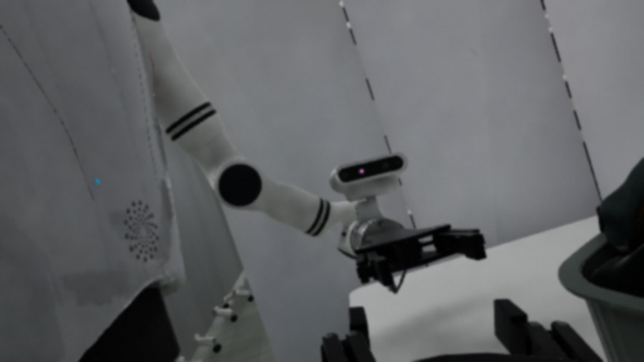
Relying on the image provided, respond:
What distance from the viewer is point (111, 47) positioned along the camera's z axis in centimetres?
27.5

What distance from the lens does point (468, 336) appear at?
535mm

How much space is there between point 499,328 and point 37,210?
0.23 meters

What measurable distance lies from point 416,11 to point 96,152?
0.79 m

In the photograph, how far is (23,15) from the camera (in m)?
0.20

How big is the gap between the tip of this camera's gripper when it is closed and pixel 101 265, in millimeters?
178

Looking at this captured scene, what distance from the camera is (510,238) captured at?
2.804 feet

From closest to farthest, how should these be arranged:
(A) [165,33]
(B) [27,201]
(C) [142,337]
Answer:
1. (B) [27,201]
2. (C) [142,337]
3. (A) [165,33]

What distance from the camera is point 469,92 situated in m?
0.84

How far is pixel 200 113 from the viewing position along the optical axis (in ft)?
1.60

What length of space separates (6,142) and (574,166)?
3.155ft

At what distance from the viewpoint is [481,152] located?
0.85 metres

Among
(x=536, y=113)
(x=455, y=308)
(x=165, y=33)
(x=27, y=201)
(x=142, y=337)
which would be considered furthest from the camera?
(x=536, y=113)

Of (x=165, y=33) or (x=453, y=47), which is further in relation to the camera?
(x=453, y=47)

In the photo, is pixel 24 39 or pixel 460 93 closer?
pixel 24 39

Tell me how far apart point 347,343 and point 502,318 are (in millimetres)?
74

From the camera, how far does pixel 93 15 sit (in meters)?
0.26

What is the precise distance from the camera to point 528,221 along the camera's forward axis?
85.0cm

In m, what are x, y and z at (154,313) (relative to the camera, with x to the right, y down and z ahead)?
(-0.136, 0.107, 0.308)

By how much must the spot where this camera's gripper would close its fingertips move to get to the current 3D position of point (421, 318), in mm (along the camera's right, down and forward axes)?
(113, 159, 444)

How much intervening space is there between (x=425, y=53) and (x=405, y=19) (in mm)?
88

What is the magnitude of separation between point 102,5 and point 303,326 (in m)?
0.76

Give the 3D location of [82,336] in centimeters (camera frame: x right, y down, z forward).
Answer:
(-12.2, 7.9, 19.3)

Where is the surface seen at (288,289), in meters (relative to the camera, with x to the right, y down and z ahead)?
(-0.076, 0.248, 0.866)

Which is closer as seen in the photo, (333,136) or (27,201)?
(27,201)

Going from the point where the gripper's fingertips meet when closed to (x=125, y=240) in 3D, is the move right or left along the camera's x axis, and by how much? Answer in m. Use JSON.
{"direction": "left", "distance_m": 0.173}

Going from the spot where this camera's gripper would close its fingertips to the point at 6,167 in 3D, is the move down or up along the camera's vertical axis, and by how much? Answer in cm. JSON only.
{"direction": "up", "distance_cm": 7.4}
